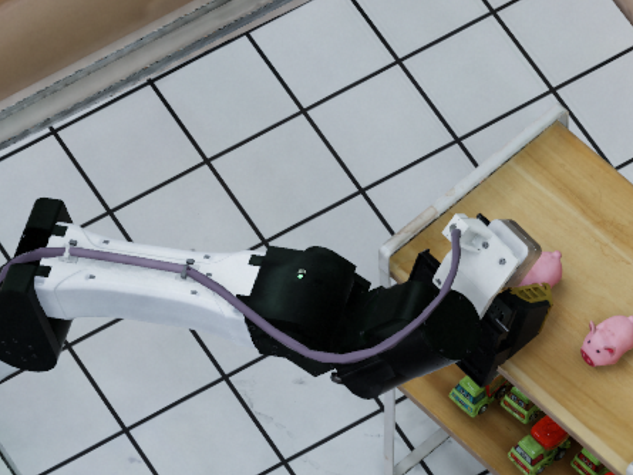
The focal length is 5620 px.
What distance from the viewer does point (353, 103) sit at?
197.28 inches

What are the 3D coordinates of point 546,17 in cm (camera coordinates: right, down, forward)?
(20.7, -19.8, 505.3)

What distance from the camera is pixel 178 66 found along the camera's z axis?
503.7 cm

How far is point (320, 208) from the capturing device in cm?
495.4

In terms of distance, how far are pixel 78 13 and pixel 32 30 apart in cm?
4.9

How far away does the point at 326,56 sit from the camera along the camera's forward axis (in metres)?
5.038

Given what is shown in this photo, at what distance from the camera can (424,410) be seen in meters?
4.664

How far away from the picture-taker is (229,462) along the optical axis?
4.821 metres

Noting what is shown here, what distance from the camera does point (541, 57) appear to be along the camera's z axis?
503.1 cm

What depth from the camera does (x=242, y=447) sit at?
4.828 metres

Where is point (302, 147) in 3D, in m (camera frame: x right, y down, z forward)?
(-0.013, -0.080, 4.988)

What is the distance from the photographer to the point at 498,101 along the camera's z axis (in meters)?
5.008

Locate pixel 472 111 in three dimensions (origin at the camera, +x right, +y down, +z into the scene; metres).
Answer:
(0.139, -0.112, 5.003)
